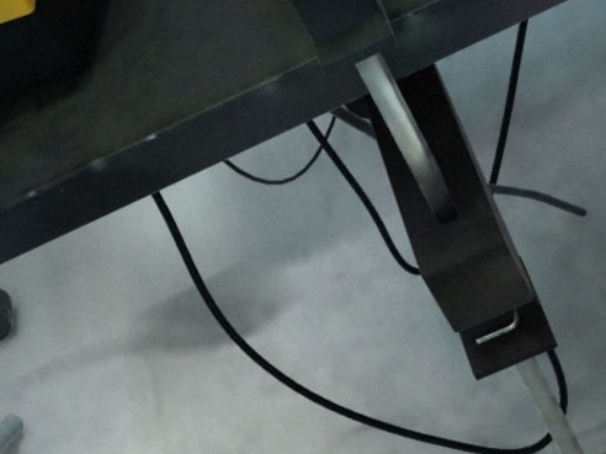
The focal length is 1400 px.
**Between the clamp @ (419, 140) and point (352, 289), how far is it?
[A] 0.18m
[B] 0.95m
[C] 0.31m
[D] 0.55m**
[B]

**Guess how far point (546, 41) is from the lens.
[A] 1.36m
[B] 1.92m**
[A]

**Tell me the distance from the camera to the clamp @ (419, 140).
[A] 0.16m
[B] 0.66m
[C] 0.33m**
[C]

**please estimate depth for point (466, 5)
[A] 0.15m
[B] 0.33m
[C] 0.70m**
[B]

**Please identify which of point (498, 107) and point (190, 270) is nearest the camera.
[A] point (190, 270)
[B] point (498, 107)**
[A]

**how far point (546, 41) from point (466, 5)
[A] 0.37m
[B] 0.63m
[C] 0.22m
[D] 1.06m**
[D]

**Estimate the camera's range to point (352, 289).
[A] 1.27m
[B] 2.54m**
[A]

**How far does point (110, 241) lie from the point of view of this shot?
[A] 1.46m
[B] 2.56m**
[A]

